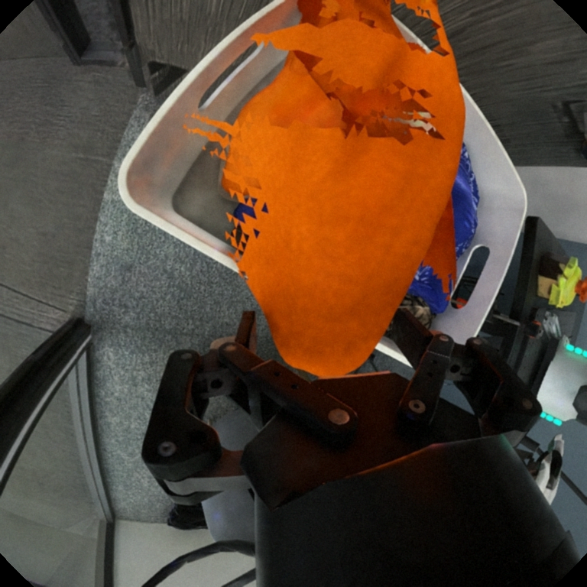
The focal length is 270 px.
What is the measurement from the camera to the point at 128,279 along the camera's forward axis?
0.847 meters

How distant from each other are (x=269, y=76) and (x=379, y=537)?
15.50 inches

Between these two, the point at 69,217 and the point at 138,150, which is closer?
the point at 138,150

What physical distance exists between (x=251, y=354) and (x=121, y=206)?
0.945 meters

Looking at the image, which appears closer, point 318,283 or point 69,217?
point 318,283

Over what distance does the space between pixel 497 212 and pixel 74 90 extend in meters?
1.329

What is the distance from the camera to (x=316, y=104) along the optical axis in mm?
174

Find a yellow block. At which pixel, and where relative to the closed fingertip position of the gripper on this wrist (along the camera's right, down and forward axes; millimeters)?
(561,291), offset (410, -17, 108)

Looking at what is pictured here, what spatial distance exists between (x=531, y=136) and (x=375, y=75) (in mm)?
575

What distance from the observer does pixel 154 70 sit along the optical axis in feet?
1.715

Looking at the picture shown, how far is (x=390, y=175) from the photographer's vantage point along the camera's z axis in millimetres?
102

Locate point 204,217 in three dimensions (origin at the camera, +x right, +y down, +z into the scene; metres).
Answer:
(-0.103, -0.088, 0.293)

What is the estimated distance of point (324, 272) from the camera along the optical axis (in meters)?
0.123

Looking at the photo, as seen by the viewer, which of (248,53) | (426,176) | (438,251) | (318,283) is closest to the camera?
(426,176)

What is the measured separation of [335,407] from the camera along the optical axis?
2.98 inches

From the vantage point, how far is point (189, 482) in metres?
0.062

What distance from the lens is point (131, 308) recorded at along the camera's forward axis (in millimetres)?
873

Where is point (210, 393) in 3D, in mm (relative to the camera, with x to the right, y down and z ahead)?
(-36, 43, 108)
